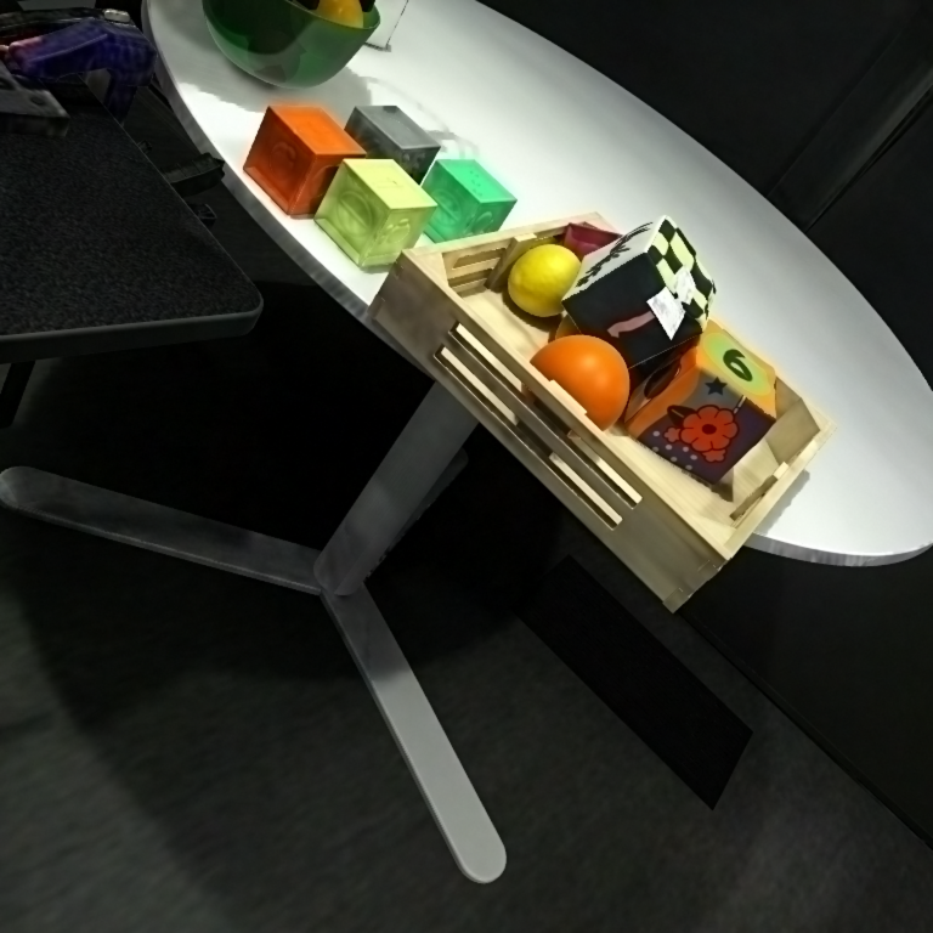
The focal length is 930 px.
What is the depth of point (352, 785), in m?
1.236
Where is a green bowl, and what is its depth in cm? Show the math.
Pixel: (294, 41)
Edges: (216, 44), (363, 44)
Size in pixels = 363 - 216 = 147 px
Actual size ≈ 12.0 cm
Depth = focal length × actual size / size in pixels = 930 × 12.0 / 147 = 75.9 cm
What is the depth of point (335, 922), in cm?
110.1
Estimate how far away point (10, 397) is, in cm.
69.2
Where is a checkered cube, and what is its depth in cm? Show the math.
Pixel: (633, 295)
Edges: (579, 330), (699, 263)
Size in pixels = √((699 - 579)² + (330 - 263)²) = 137 px
Actual size ≈ 10.1 cm
Depth = focal length × actual size / size in pixels = 930 × 10.1 / 137 = 68.6 cm
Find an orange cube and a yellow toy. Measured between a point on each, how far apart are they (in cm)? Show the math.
Orange cube: at (292, 179), depth ≈ 65.7 cm
Yellow toy: at (532, 273), depth ≈ 70.9 cm
Gap across the image ≈ 18.2 cm
Depth gap = 70.9 - 65.7 = 5.2 cm
Total distance = √(gap across the image² + depth gap²) = √(18.2² + 5.2²) = 18.9 cm
